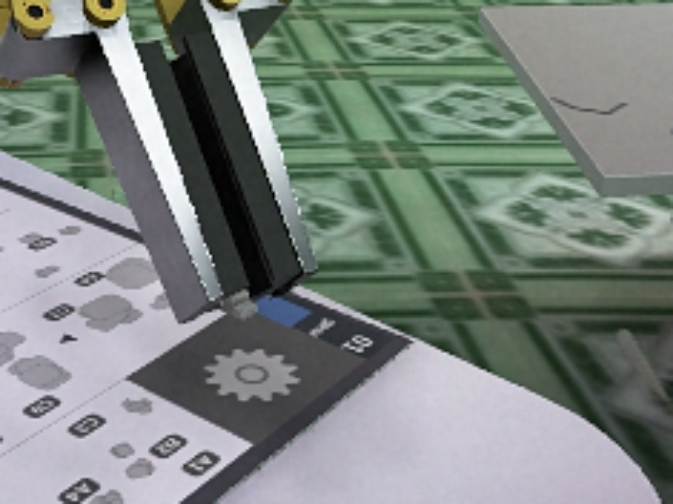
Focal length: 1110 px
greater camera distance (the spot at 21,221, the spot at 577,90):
spot at 577,90
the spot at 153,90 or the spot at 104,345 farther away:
spot at 104,345
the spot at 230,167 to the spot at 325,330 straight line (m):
0.10
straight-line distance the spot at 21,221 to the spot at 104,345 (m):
0.10
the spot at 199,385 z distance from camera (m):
0.33
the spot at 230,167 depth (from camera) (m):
0.27
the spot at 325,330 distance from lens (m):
0.36
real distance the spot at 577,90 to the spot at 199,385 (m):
0.43
